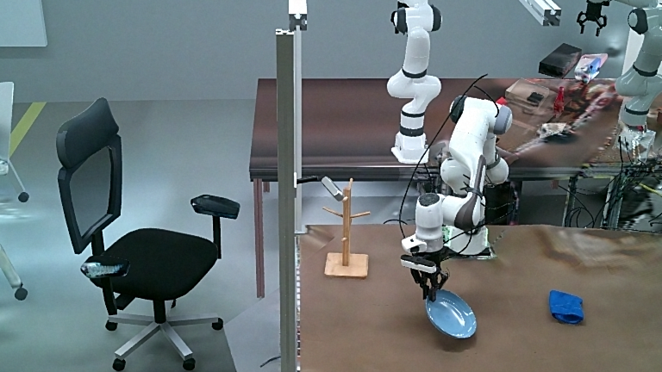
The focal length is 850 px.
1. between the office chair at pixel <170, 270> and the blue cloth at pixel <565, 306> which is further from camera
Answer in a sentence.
My answer is the office chair.
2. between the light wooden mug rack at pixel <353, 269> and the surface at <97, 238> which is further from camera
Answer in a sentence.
My answer is the surface at <97, 238>.
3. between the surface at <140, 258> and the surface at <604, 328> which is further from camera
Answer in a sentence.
My answer is the surface at <140, 258>.
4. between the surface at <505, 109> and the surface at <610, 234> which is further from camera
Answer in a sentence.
My answer is the surface at <610, 234>.
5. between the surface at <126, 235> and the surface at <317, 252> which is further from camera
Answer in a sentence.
My answer is the surface at <126, 235>.
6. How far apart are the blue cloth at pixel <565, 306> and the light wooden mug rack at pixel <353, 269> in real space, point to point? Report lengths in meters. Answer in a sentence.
My estimate is 0.78 m.
